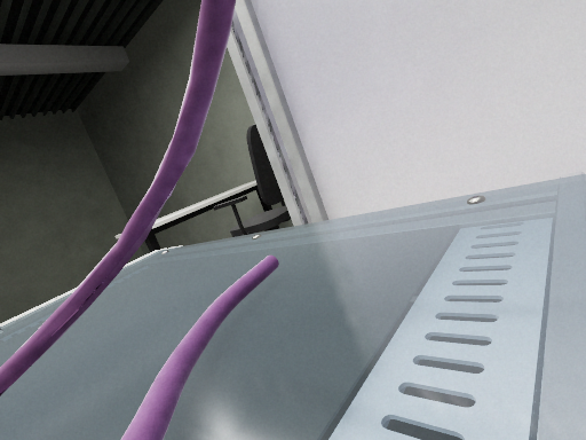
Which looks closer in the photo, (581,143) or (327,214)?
(581,143)

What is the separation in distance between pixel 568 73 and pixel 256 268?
0.203 meters

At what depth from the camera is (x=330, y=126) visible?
28.8 centimetres

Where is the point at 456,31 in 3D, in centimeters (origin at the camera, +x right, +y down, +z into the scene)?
(10.2, -11.8, 20.9)

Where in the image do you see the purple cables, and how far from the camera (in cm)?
(158, 424), 8.3 cm

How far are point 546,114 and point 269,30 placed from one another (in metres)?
0.219

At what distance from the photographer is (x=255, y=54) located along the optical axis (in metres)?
0.298

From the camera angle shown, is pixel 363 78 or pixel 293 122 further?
pixel 293 122

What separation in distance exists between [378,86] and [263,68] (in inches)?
4.23

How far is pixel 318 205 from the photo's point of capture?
1.046ft

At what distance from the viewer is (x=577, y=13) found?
0.175m

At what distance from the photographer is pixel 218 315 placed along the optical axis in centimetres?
14.4

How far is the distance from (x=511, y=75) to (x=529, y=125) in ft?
0.106

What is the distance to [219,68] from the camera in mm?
88

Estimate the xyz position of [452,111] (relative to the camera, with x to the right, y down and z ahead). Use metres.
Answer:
(0.108, -0.073, 0.227)

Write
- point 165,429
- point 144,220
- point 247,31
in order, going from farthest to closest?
point 247,31, point 144,220, point 165,429

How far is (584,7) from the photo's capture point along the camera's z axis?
0.565 feet

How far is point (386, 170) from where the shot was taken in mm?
272
